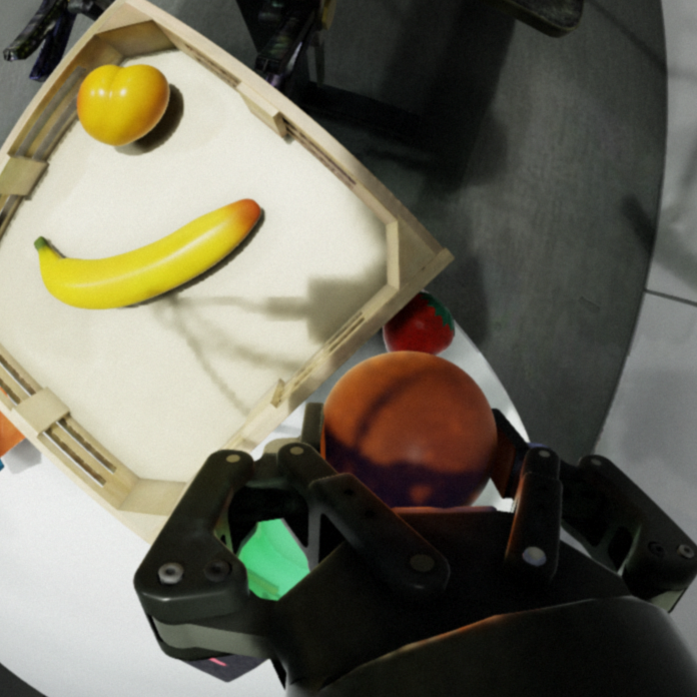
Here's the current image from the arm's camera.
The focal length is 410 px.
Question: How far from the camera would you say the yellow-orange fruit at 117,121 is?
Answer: 19.5 centimetres

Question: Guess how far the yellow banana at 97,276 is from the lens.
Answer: 22.8 centimetres

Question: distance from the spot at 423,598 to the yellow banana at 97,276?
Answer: 25.8 centimetres

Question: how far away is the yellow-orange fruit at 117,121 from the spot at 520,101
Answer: 105.8 centimetres

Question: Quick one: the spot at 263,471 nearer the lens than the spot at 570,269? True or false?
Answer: true

